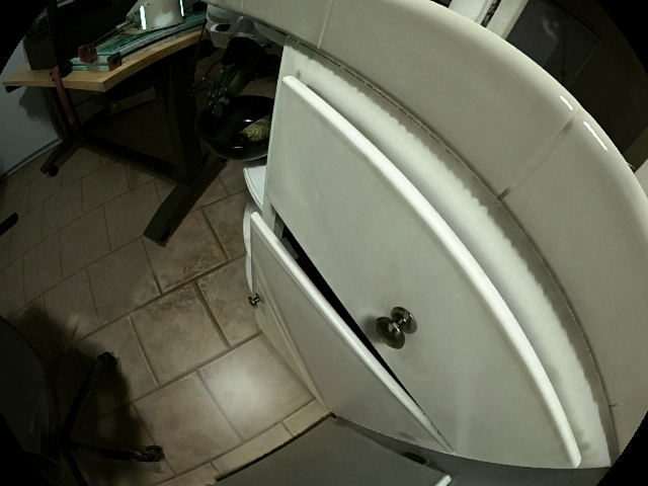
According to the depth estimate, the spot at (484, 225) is 4.5 inches from the camera.
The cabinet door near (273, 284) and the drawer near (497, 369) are 12.3 inches apart.
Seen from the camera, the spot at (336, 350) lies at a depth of 11.9 inches.
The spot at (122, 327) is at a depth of 27.3 inches.
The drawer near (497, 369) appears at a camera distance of 4.7 inches.
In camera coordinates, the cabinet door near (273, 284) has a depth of 14.6 inches.
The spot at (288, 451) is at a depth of 21.8 inches.
